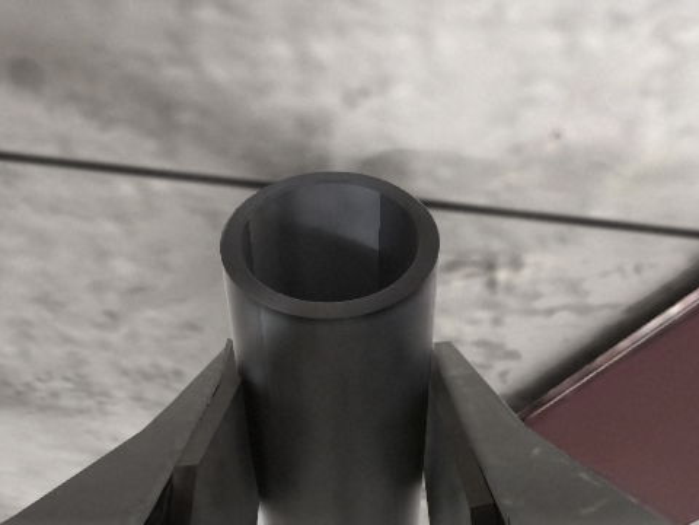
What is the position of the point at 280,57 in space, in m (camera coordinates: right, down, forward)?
(-0.010, -0.028, 0.129)

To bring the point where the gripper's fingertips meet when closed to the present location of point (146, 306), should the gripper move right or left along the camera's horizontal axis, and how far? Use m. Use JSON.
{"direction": "left", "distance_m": 0.034}

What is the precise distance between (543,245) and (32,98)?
82mm

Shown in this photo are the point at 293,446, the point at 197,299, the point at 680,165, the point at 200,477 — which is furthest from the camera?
the point at 197,299

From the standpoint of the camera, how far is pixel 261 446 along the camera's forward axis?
0.408 ft

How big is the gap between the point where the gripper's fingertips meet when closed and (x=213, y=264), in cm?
2.8

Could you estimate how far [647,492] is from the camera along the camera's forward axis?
0.185 m

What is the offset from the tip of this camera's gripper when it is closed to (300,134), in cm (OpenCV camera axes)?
(-0.5, -3.0, -0.2)

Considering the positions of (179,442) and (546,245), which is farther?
(546,245)

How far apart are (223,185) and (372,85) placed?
29 mm

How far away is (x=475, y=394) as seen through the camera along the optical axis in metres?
0.114

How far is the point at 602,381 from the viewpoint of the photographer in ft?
0.534

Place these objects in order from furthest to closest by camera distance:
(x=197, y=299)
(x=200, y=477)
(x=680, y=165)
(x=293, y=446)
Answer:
(x=197, y=299) > (x=680, y=165) > (x=293, y=446) > (x=200, y=477)

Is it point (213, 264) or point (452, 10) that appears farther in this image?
point (213, 264)

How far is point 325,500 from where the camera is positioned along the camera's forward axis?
125 mm

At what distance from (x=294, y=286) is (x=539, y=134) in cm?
4.2

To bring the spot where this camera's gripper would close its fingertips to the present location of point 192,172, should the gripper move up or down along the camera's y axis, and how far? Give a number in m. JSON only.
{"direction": "up", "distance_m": 0.025}

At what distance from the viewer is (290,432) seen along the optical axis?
117mm

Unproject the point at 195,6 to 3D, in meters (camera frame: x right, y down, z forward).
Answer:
(-0.020, -0.034, 0.123)

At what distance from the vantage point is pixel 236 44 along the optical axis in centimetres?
12.7

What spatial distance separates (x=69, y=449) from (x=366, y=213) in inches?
4.13

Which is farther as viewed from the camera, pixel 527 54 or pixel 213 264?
pixel 213 264

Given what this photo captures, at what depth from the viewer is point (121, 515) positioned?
0.272ft

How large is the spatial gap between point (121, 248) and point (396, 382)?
62 mm

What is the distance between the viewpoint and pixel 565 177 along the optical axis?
0.467 ft

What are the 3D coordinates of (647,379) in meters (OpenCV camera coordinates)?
(0.051, 0.020, 0.163)
